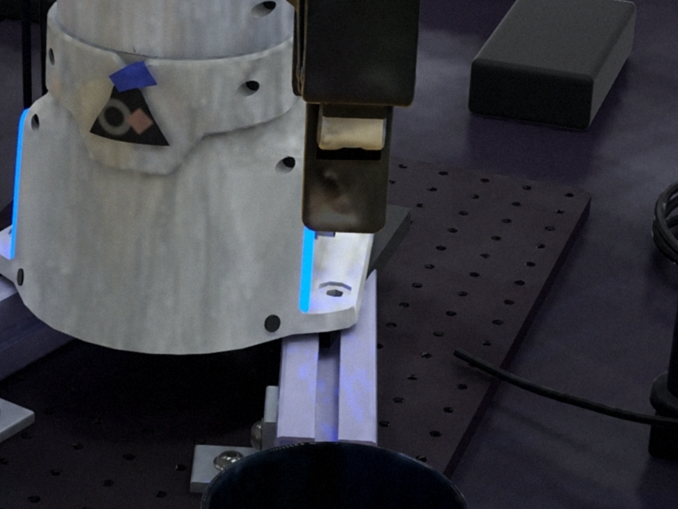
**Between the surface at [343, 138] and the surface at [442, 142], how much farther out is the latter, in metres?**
0.92 meters

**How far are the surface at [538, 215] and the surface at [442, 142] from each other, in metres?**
0.14 meters

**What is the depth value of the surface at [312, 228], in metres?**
0.63 meters

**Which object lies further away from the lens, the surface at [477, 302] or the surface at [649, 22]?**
The surface at [649, 22]

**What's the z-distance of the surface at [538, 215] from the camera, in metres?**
1.40 meters

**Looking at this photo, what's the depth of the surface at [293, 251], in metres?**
1.13 meters

